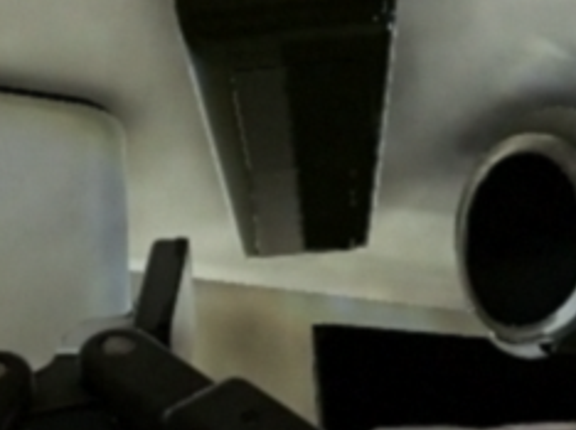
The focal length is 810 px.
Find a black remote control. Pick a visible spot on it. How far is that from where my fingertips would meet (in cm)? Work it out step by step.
Where the fingertips would meet: at (395, 250), depth: about 17.2 cm
Black remote control: at (340, 6), depth: about 17.6 cm
Forward = object depth - fingertip depth = 17.6 - 17.2 = 0.4 cm
Right of the fingertips: about -1.0 cm
Down from the fingertips: about -5.7 cm
Total distance = sqrt(forward^2 + right^2 + down^2) = sqrt(0.4^2 + (-1.0)^2 + (-5.7)^2) = 5.8 cm
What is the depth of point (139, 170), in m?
0.293
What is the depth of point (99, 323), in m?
0.133
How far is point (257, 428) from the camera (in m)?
0.092
